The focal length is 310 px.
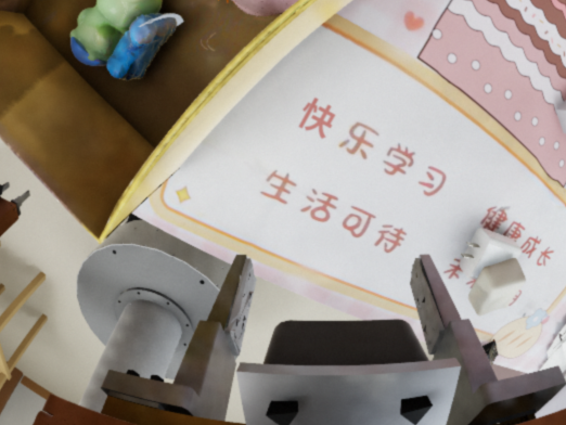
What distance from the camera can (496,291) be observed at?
21.9 cm

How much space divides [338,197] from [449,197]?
0.099 m

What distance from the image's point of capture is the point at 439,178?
0.783 feet

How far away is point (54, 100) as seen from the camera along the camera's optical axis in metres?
0.171

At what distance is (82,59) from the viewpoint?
17.2 cm

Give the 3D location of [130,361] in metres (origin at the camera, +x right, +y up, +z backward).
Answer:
(-0.355, -0.329, -0.600)

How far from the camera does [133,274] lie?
2.484ft

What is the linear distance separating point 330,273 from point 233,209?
105 millimetres

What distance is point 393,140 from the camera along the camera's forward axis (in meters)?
0.228

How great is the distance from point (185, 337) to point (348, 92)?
0.828 meters

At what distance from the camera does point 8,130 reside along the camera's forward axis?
0.124m

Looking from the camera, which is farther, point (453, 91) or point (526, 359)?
point (526, 359)

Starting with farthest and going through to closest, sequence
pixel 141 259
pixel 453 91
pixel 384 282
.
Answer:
pixel 141 259
pixel 384 282
pixel 453 91

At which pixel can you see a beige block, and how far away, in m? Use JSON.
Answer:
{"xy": [498, 283], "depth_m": 0.220}

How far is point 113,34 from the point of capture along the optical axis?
17.1cm

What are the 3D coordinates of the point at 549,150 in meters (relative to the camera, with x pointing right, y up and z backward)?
(0.253, 0.063, -0.219)

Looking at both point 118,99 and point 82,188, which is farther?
point 118,99

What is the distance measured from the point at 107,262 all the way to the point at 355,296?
2.330ft
